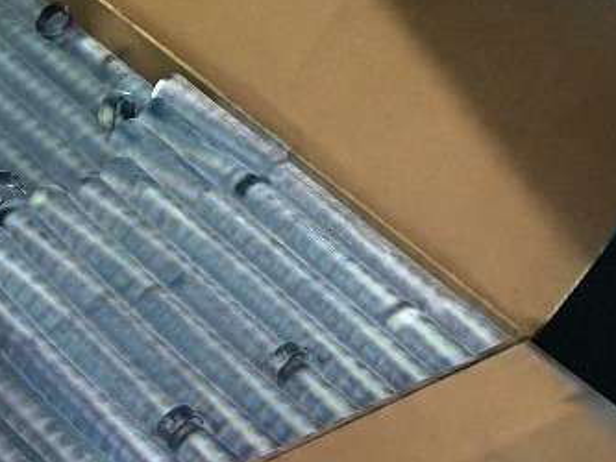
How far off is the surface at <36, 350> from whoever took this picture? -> Somewhere near 907mm.
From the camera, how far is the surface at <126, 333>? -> That's 921mm.
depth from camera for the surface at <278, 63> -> Somewhere near 1033mm.
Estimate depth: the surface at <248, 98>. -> It's roughly 1038mm from the lens.
